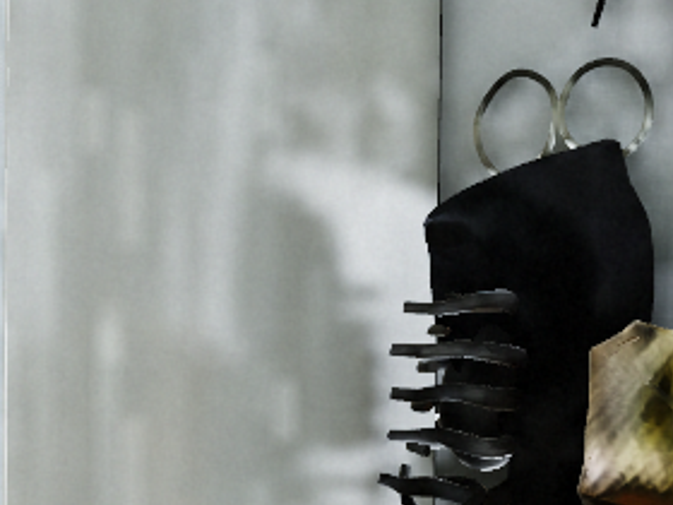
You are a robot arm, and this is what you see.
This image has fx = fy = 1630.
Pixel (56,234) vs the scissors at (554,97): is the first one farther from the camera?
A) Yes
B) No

B) No

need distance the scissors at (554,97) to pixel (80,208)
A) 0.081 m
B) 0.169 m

B) 0.169 m

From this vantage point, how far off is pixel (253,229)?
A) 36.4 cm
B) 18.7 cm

A) 36.4 cm

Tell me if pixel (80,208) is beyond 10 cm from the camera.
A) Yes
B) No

A) Yes

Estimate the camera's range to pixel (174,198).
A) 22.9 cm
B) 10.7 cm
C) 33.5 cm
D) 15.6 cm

C) 33.5 cm

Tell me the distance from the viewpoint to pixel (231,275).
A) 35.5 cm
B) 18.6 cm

A) 35.5 cm

